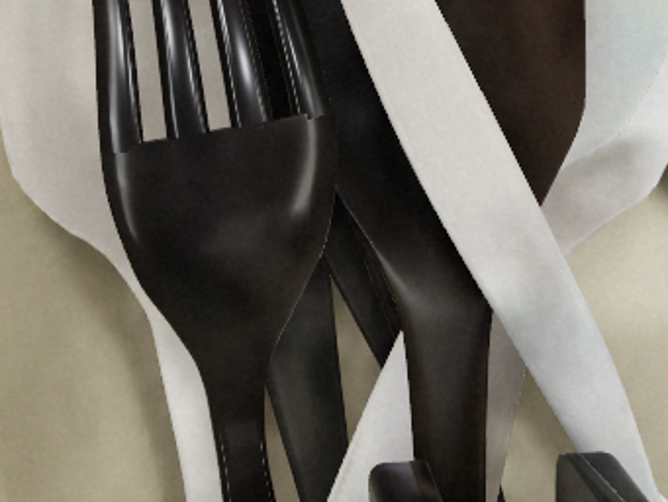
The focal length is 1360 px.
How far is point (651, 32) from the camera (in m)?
0.162
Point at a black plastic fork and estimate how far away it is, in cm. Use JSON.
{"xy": [222, 199], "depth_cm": 15.9}
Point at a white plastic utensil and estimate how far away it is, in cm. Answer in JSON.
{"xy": [447, 150], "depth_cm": 15.4}
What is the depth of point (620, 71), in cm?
16.2
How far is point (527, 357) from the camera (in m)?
0.161
